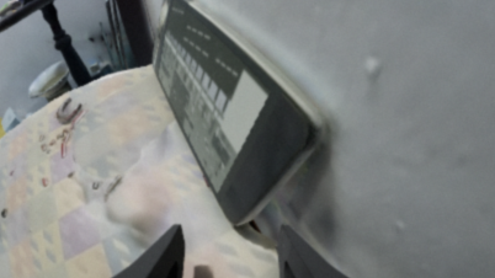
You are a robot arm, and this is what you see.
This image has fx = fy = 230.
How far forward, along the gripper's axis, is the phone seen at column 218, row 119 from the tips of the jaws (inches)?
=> 1.2 inches
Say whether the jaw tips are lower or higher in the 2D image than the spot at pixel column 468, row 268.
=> higher
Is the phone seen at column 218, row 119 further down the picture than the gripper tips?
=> no
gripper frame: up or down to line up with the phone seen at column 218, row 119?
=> up
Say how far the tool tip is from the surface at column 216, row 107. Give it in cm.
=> 5.5 centimeters
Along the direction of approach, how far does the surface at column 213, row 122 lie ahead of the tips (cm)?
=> 3.4 centimeters
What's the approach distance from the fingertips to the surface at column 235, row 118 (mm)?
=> 21 millimeters
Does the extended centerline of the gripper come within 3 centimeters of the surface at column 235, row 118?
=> no
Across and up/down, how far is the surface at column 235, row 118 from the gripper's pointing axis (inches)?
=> right by 0.1 inches and up by 1.7 inches
